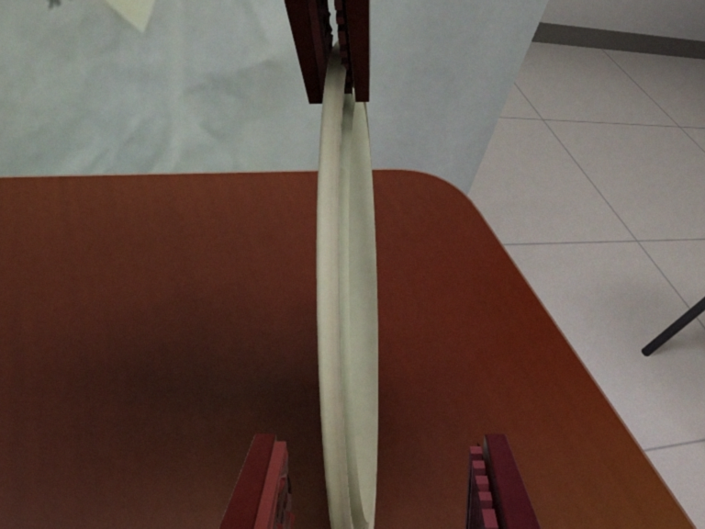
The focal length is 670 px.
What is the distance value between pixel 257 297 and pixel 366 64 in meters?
0.228

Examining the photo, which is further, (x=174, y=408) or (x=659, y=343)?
(x=659, y=343)

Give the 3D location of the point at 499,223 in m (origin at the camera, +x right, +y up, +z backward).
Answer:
(0.389, 0.108, -1.753)

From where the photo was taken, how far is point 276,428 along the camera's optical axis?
1.080 ft

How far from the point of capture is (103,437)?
308mm

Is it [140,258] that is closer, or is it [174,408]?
[174,408]

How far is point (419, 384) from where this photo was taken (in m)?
0.367

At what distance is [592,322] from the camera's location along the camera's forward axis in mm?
1549

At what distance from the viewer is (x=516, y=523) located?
102 mm

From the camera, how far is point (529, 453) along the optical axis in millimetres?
348

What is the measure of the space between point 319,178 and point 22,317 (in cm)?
25.1

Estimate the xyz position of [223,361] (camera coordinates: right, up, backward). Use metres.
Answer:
(-0.067, -0.050, -0.351)

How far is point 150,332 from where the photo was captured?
355 mm

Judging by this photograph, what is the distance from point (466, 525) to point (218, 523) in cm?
19.3

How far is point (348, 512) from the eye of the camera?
163mm

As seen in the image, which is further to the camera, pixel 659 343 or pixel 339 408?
pixel 659 343

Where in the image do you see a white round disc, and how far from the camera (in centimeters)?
[352, 323], 17.6 centimeters

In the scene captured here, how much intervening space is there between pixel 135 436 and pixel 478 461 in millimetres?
233
